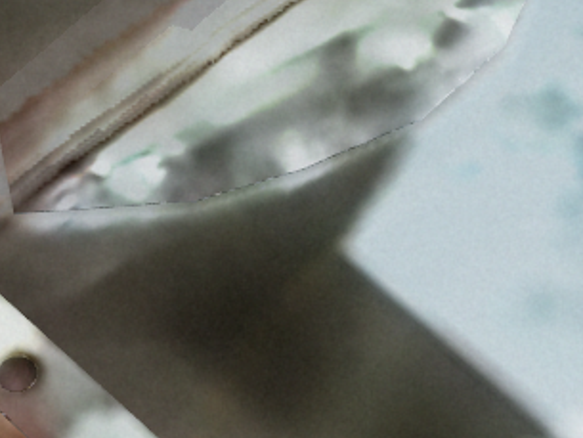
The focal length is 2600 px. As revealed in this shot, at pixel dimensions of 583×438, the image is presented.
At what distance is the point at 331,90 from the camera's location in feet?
1.212

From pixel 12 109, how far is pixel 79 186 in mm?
17

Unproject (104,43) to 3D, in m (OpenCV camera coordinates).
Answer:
(-0.027, -0.025, 0.375)

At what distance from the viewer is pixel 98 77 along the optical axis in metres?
0.372

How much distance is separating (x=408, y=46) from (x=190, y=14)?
3.2 centimetres

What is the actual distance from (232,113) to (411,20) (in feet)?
0.100

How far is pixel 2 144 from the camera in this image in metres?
0.368

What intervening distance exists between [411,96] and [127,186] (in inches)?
1.68

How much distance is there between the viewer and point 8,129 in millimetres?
369

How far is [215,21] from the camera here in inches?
14.82

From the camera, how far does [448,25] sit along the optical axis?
1.230 feet

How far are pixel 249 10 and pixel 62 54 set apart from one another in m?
0.028

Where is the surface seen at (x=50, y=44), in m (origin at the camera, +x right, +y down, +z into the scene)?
(-0.035, -0.025, 0.376)

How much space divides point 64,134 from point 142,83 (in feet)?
0.046

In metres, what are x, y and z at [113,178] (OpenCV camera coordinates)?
(-0.025, -0.006, 0.363)

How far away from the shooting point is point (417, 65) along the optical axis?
371 millimetres

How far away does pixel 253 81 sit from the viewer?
37.1 centimetres

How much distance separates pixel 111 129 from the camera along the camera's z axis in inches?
14.47
